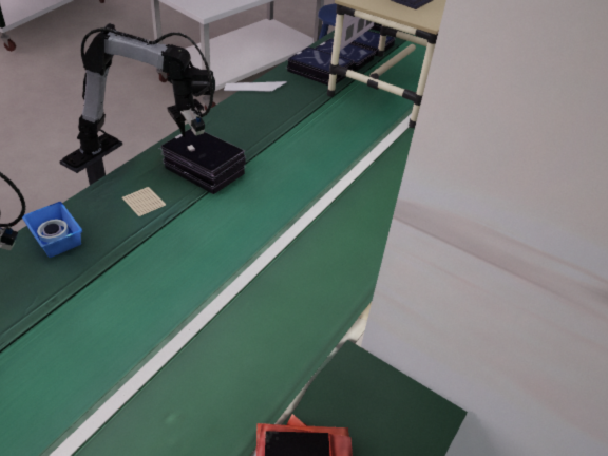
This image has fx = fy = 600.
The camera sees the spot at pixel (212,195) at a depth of 1.94 m.
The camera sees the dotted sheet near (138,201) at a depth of 1.90 m.
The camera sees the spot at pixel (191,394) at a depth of 1.41 m.
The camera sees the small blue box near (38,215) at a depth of 1.77 m.
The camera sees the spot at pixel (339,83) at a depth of 2.52 m.
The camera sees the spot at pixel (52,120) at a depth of 3.47 m.
